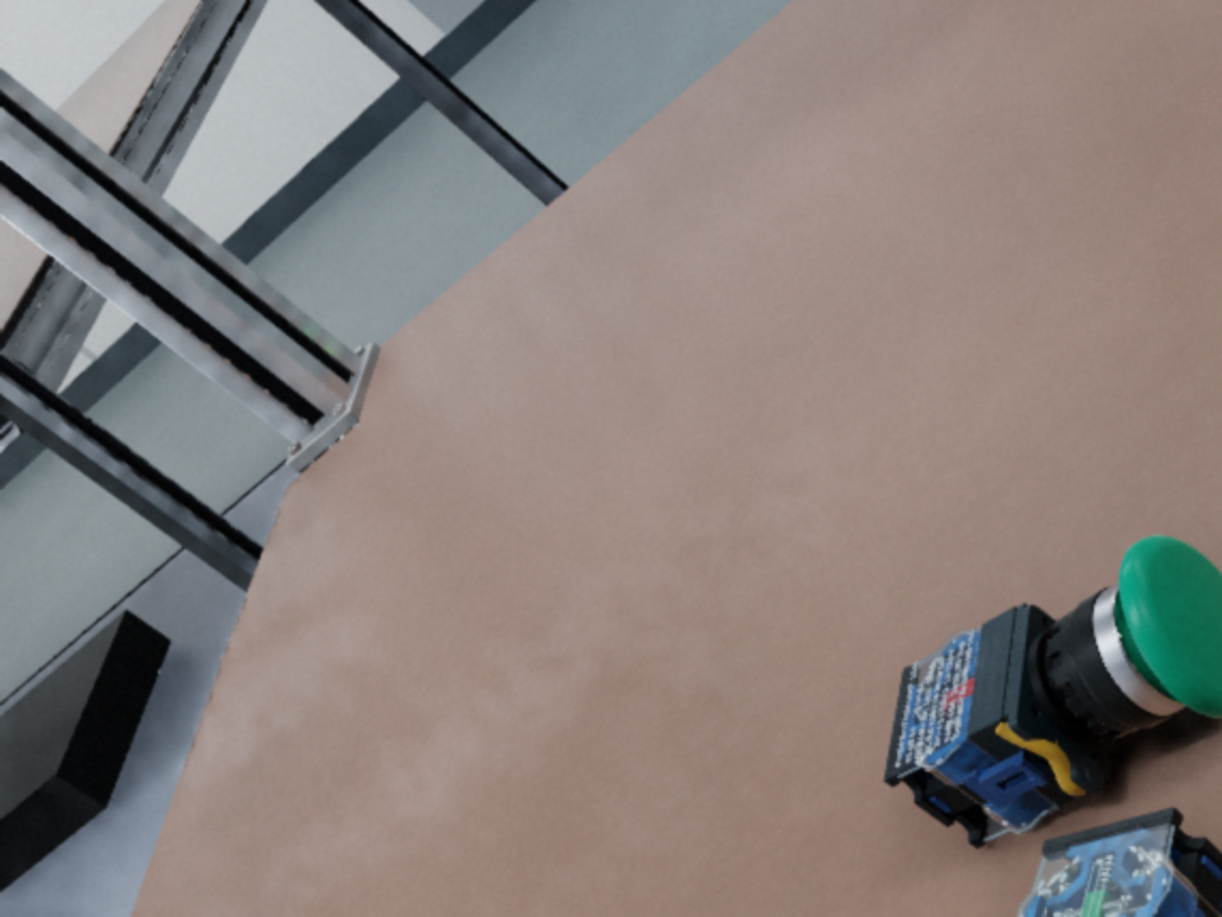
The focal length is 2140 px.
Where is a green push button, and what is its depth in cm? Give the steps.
Location: (1133, 648)
Opposite edges: (1015, 607), (1110, 775)
Size in the image = √((1110 - 1015)² + (775 - 607)²) = 193 px
Physical size ≈ 4.1 cm
Distance = focal length · physical size / size in the image = 2140 · 4.1 / 193 = 45.5 cm
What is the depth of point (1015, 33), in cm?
77.1
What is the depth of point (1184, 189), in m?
0.609
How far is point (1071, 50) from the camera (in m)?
0.727
